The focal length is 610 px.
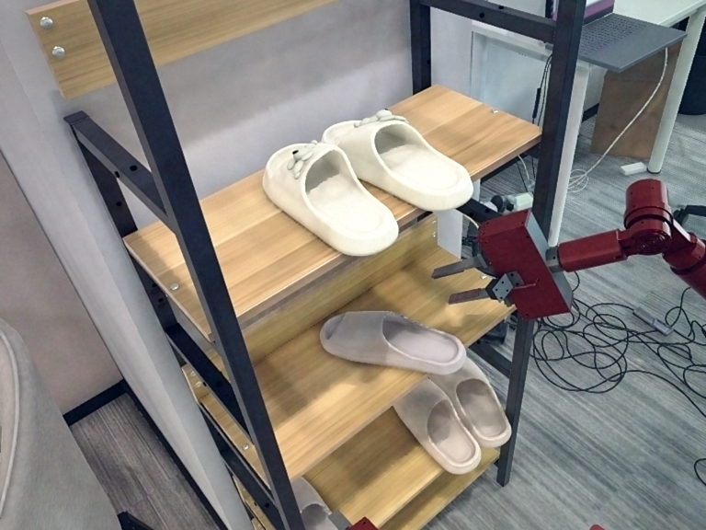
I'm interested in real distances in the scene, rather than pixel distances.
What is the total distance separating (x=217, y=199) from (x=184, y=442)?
670 mm

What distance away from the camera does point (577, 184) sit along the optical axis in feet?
8.41

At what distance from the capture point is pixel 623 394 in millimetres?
1790

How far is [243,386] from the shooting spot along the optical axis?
27.70 inches

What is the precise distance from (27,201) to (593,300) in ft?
5.71

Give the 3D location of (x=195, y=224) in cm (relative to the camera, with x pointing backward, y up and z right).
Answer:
(-54.8, 3.6, -14.2)

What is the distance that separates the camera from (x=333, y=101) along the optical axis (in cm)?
100.1

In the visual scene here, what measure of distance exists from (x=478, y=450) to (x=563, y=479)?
44.6 cm

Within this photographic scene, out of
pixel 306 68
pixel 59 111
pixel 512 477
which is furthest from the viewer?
pixel 512 477

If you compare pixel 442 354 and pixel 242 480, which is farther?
pixel 242 480

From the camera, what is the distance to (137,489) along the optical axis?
1.69m

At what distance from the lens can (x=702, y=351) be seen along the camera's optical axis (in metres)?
1.88

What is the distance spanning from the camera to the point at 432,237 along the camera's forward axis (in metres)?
1.28

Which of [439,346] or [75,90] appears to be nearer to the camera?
[75,90]

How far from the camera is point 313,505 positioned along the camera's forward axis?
1.27m

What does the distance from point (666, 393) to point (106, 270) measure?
1599mm

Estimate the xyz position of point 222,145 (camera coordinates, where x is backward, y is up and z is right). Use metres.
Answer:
(-0.904, 0.178, -0.195)
